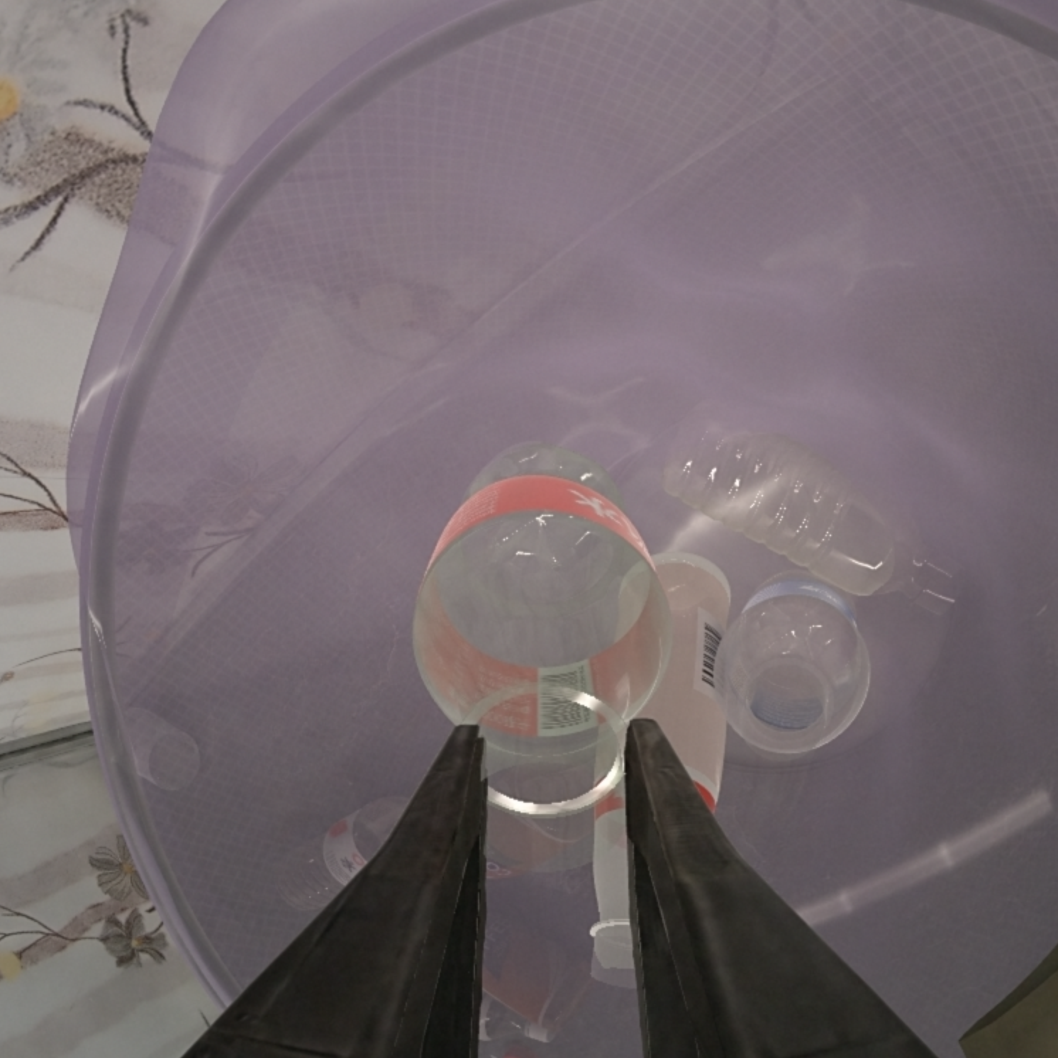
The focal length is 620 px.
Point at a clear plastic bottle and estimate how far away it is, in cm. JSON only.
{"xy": [541, 646], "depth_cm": 11.2}
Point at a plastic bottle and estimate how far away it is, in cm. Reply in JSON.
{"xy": [816, 685], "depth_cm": 17.4}
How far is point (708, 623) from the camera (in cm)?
27.4
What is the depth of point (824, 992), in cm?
4.3
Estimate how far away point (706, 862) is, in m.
0.063
